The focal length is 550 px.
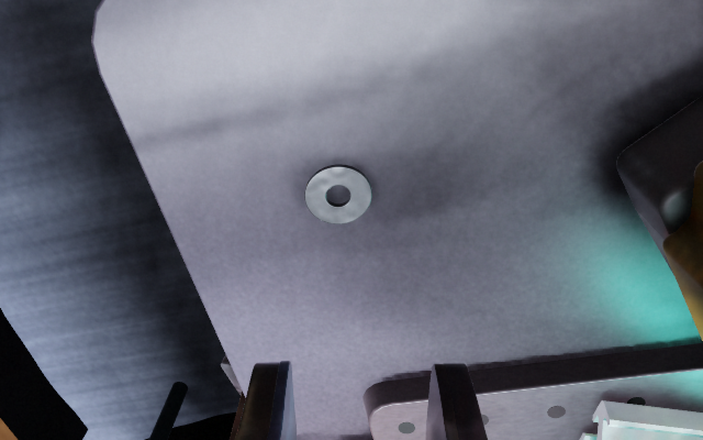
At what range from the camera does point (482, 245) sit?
0.557 feet

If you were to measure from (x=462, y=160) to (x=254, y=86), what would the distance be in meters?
0.061

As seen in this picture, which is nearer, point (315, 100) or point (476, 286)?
point (315, 100)

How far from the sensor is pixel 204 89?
150 mm

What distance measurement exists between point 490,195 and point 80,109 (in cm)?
106.8

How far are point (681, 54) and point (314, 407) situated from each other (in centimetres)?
16.4

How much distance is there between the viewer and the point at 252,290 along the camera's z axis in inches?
7.20

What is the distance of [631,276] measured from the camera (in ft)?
0.567

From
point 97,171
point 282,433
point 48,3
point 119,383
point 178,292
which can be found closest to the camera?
point 282,433

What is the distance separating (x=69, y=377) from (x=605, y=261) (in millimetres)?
1526

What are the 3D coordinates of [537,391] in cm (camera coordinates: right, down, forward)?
(6.1, 5.6, 18.1)

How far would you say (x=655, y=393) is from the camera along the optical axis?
179mm

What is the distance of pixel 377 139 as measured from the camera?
154 millimetres

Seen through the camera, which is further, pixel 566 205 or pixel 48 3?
pixel 48 3

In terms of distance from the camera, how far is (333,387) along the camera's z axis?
0.203 m

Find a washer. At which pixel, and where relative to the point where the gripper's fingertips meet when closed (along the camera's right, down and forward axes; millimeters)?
(331, 175), offset (-8, -49, 45)

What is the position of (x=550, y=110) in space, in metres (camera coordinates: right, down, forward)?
(0.053, -0.029, 0.148)

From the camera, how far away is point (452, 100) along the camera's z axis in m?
0.148
